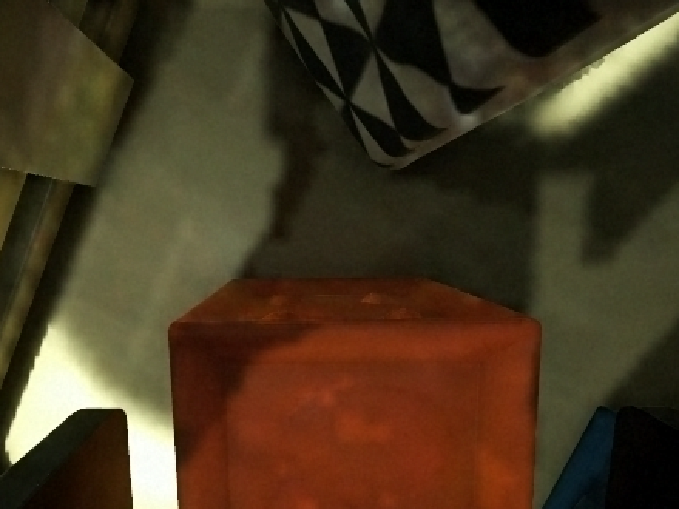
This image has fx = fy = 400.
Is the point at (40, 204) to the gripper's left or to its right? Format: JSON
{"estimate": "left"}
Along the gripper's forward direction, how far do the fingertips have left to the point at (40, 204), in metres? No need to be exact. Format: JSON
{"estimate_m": 0.03}
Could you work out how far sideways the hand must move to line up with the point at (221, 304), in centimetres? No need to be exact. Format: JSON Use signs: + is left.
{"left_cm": 3}
